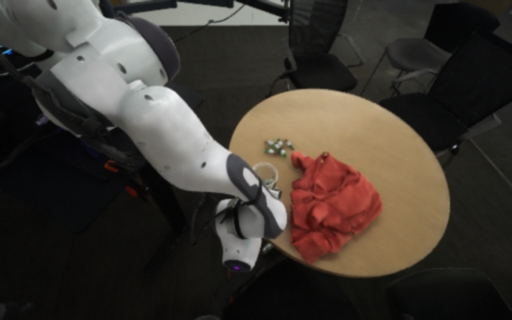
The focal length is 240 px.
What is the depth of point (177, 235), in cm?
144.2
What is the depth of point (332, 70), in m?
1.821
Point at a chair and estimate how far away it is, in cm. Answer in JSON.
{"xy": [449, 104], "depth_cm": 166.3}
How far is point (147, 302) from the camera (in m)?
1.283
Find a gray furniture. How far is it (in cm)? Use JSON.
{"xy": [404, 56], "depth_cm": 188.9}
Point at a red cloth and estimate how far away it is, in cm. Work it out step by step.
Location: (338, 197)
Opposite edges: (334, 252), (337, 160)
Size in pixels = √((337 − 334)² + (252 − 160)²) = 92 px
Real size ≈ 33.0 cm
Distance from the camera = focal length × real size / size in pixels = 240 × 33.0 / 92 = 86.1 cm
